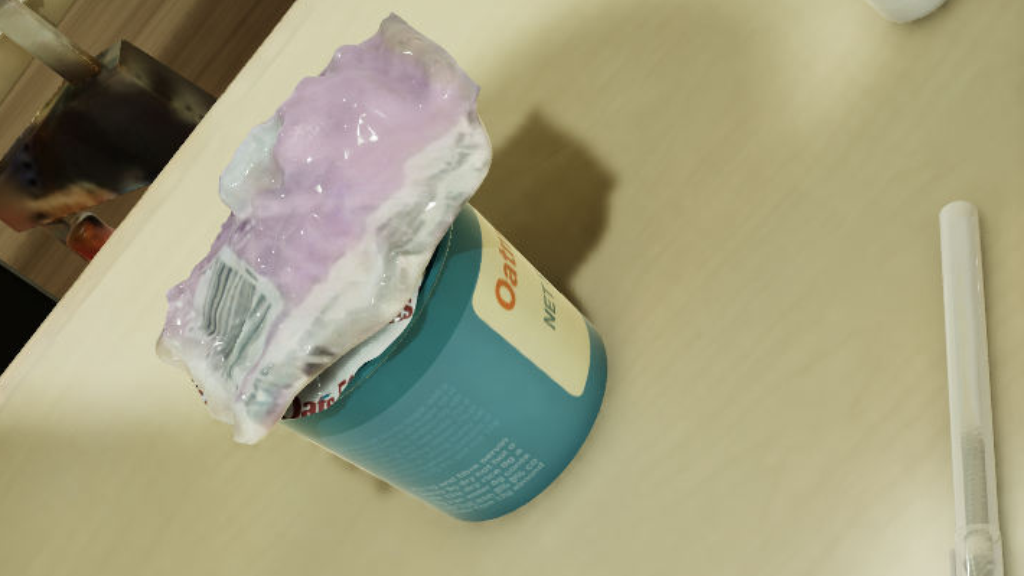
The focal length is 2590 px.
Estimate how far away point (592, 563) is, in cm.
72.0
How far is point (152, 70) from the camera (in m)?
1.076
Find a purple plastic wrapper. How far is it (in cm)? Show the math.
Position in the image: (315, 201)
Opposite edges: (176, 366), (471, 79)
Span in the image = √((471 − 176)² + (366 − 79)²) = 412 px
True span ≈ 11.7 cm
Depth = focal length × true span ÷ span in the image = 2590 × 11.7 ÷ 412 = 73.6 cm
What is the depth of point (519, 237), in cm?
82.1
